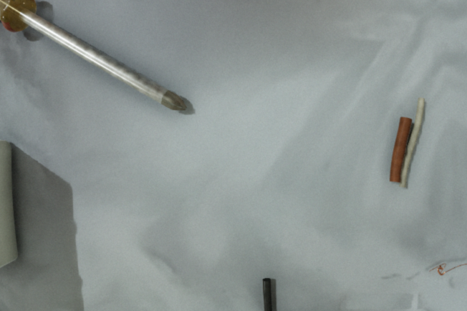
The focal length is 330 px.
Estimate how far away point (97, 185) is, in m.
0.116
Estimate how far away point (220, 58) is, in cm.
11.8
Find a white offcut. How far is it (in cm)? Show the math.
Pixel: (403, 171)
Edges: (401, 187), (423, 97)
Size in pixels = sqrt((423 - 401)^2 + (187 - 97)^2) = 93 px
Physical size: about 3.4 cm
Depth = focal length * physical size / size in pixels = 330 * 3.4 / 93 = 12.1 cm
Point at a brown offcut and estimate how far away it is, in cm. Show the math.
Pixel: (404, 126)
Edges: (393, 181), (406, 117)
Size in pixels = sqrt((406 - 393)^2 + (181 - 117)^2) = 65 px
Physical size: about 2.3 cm
Depth = focal length * physical size / size in pixels = 330 * 2.3 / 65 = 11.7 cm
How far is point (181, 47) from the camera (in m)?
0.118
